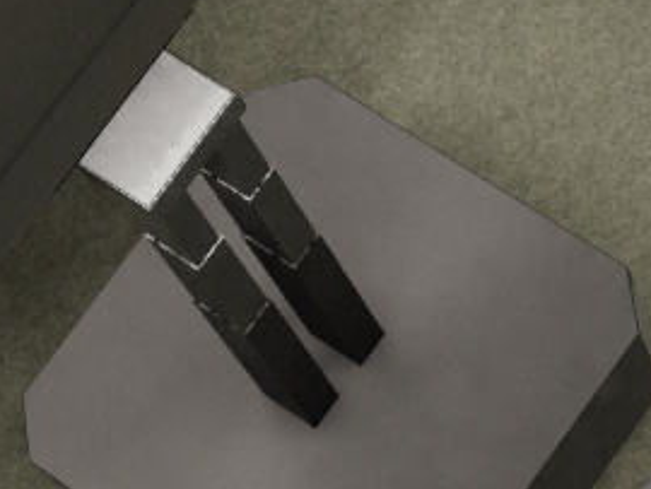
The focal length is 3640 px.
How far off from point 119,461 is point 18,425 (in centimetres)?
35.0

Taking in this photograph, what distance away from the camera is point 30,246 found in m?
4.865

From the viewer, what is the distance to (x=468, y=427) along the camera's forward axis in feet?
14.357

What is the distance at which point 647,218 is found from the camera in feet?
15.364

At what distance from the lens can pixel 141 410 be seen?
4.480 meters

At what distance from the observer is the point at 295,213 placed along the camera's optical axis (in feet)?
13.268

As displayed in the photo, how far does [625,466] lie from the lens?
457.3 centimetres

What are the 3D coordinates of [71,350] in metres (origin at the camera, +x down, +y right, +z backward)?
(0.132, -0.316, -4.530)

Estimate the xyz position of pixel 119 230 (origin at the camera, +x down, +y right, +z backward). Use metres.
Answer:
(-0.019, -0.274, -4.844)

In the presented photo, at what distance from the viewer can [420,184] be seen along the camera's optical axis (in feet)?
14.769

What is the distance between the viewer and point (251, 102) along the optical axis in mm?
4593

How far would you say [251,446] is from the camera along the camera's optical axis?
443.0 cm

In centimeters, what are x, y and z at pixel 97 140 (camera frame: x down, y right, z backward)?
(-10.7, -23.6, -376.6)
